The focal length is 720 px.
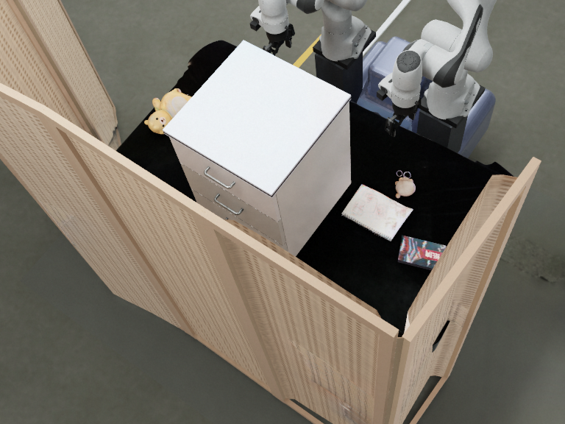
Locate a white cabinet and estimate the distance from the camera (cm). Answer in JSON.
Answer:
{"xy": [267, 147], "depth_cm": 205.8}

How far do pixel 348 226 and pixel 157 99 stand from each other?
0.917 meters

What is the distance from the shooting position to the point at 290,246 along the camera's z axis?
7.780ft

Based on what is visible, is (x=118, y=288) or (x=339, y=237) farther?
(x=118, y=288)

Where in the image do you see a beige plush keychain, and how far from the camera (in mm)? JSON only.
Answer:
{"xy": [404, 182], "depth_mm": 2570}

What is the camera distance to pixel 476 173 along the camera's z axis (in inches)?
102.75

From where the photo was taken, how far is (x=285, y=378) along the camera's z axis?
2.704 metres

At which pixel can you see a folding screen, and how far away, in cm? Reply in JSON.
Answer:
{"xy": [233, 274], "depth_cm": 178.3}

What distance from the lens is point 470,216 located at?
1563 millimetres

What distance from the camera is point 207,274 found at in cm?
201.6

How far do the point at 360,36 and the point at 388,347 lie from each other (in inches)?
68.94

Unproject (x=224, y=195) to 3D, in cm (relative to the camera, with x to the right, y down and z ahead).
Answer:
(-18.2, -5.2, 226.9)

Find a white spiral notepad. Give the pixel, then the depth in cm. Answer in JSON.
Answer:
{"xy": [366, 200], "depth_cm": 259.1}

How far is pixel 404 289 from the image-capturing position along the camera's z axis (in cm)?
243.2

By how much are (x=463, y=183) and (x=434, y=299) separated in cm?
128.4

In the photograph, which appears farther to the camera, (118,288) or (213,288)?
(118,288)

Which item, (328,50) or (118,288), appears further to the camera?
(118,288)

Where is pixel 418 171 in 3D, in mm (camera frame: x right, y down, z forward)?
(499, -149, 2637)

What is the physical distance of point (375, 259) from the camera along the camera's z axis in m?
2.492

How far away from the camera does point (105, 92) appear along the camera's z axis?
365.4cm

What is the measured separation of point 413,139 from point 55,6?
1.582 m
